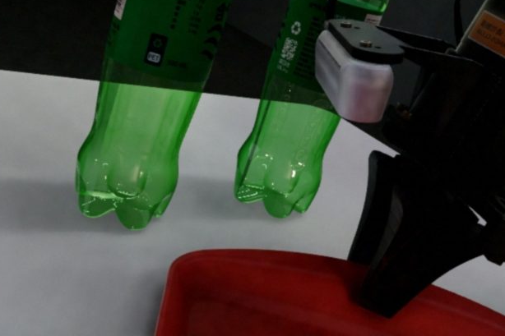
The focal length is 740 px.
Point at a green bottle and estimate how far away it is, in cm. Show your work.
Pixel: (132, 121)
Edge pixels: (99, 80), (195, 108)
Apparent span = sqrt((195 - 99)**2 + (108 - 80)**2) = 100 px
Actual span ~ 5.8 cm
Depth = focal length * actual span / apparent span = 740 * 5.8 / 100 = 42.9 cm
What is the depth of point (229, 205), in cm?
52.4
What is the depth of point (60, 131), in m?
0.560
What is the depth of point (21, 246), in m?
0.393
